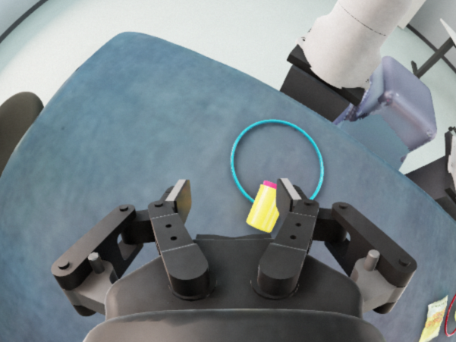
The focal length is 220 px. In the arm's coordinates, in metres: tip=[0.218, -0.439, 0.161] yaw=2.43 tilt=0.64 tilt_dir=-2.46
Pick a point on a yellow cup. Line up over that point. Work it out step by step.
Yellow cup: pixel (262, 208)
Spot straight below the gripper: (220, 213)
Offset right in the picture ≈ 0.047 m
Offset up in the picture ≈ 0.002 m
Picture right, in the arm's axes = (cos(yaw), sin(yaw)) = (cos(2.43), sin(2.43)) = (-0.757, 0.653)
Picture up, in the arm's axes = (-sin(yaw), cos(yaw)) = (-0.653, -0.757)
Move = offset right × picture right + offset up × picture up = 0.047 × (-0.757, 0.653) + 0.002 × (-0.653, -0.757) = (-0.037, 0.029) m
New position = tip + move = (0.218, -0.439) + (-0.037, 0.029) = (0.181, -0.410) m
Length of the move = √((-0.037)² + 0.029²) = 0.047 m
Lined up before moving (within 0.02 m)? 0.047 ≥ 0.02, so no
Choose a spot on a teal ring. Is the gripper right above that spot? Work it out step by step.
Teal ring: pixel (300, 130)
Spot straight below the gripper: (220, 213)
Offset right in the picture ≈ 0.126 m
Offset up in the picture ≈ 0.130 m
Picture right, in the arm's axes = (cos(yaw), sin(yaw)) = (cos(2.43), sin(2.43)) = (-0.757, 0.653)
Picture up, in the arm's axes = (-sin(yaw), cos(yaw)) = (-0.653, -0.757)
Move = offset right × picture right + offset up × picture up = 0.126 × (-0.757, 0.653) + 0.130 × (-0.653, -0.757) = (-0.180, -0.016) m
New position = tip + move = (0.218, -0.439) + (-0.180, -0.016) = (0.038, -0.455) m
Length of the move = √((-0.180)² + (-0.016)²) = 0.181 m
Lined up (within 0.02 m)? 0.181 ≥ 0.02, so no
